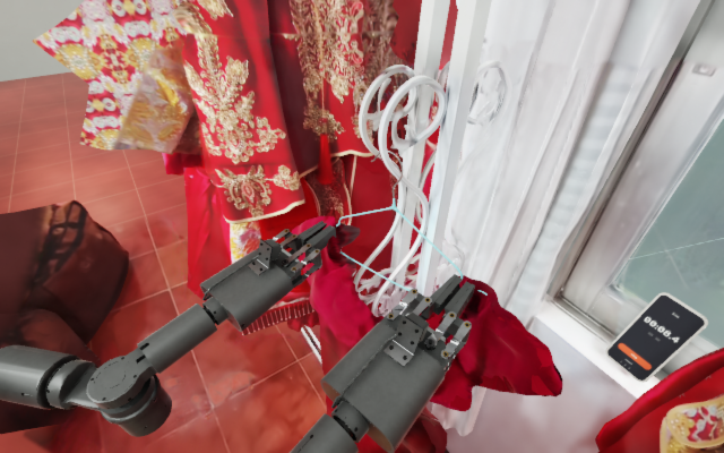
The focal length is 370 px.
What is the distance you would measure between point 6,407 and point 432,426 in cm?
151.3

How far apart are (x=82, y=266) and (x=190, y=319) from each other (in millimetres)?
1741

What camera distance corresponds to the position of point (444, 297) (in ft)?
1.494

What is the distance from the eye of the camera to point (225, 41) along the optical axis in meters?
0.551

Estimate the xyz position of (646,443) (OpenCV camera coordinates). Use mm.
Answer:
(383, 291, 491)

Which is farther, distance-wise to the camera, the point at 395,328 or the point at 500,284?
the point at 500,284

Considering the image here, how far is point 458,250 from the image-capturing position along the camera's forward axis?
0.738 metres

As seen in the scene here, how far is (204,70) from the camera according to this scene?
56.8cm

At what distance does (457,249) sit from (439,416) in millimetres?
700

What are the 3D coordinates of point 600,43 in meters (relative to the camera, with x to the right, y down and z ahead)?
(0.320, -0.245, 0.490)

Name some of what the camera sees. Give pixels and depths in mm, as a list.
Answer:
- black phone (647, 351): 684 mm
- white metal clothes rack (445, 165): 532 mm

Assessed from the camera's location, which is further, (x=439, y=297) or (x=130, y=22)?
(x=130, y=22)

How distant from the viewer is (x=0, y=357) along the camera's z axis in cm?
46.5

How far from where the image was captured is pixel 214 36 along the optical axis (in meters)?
0.549

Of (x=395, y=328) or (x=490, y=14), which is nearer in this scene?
(x=395, y=328)

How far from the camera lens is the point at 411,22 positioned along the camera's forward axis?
631mm

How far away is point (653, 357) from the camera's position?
677 mm

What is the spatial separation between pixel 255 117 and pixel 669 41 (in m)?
0.598
